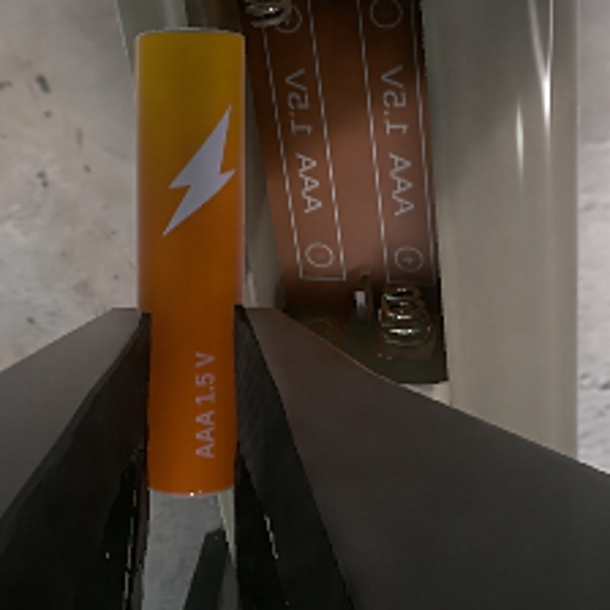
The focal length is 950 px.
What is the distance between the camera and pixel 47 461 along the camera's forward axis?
0.042 m

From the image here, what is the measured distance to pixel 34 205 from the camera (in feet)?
0.454

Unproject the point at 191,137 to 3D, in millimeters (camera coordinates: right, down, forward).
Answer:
(-10, -15, 83)

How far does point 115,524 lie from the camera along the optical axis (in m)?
0.082

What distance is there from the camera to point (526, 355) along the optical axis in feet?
0.362

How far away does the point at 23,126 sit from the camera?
0.130 m

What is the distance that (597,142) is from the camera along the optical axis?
0.111 meters

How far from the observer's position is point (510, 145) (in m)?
0.096

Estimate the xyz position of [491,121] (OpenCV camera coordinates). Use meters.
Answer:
(0.018, -0.018, 0.094)

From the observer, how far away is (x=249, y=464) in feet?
0.236

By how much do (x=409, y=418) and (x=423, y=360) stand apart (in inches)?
2.37

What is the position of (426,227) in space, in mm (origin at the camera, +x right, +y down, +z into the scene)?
(14, -9, 113)

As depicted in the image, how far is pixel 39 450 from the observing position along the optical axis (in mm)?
45
